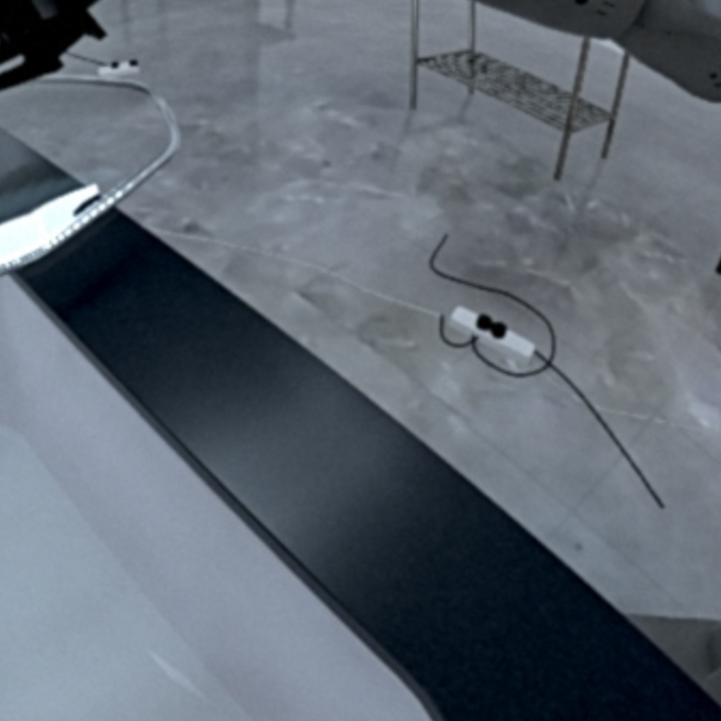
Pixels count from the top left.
[request] Estimate depth: the surface at (168, 127).
[reply] 0.376 meters.
[request] How far apart, point to point, are the surface at (593, 33) and the surface at (84, 295)?
[reply] 0.403 meters.
[request] Which lies at the greater depth: the surface at (310, 473) or the surface at (84, 295)?
[reply] The surface at (84, 295).
